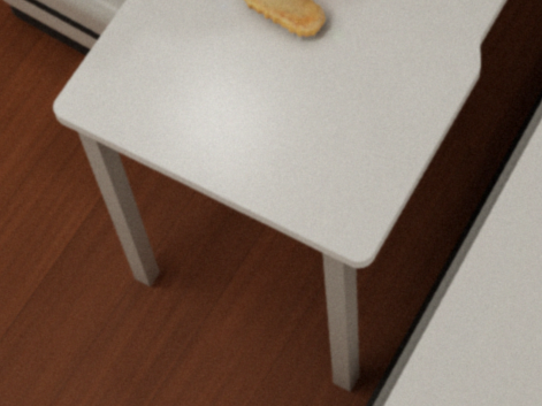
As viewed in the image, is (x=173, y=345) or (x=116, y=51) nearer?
(x=116, y=51)

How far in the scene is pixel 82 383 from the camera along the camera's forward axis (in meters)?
2.926

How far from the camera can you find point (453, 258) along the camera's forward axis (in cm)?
290.8

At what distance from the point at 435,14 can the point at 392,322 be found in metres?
0.790

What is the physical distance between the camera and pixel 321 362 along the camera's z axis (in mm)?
2914

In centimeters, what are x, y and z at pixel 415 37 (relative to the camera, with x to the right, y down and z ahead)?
(24.1, -27.5, 236.9)

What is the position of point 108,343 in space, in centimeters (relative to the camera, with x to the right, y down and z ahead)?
(-33.8, 29.2, 296.1)

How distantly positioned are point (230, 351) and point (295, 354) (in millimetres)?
133

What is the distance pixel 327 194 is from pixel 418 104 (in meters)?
0.218

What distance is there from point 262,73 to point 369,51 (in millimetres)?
181

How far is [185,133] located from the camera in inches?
91.27

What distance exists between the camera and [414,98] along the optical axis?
2.319 meters

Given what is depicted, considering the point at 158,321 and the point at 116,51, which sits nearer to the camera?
the point at 116,51

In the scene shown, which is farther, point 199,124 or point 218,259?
point 218,259

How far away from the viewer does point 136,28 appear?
2413 millimetres

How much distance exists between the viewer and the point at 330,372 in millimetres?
2904

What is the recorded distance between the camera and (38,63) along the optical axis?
3.269 metres
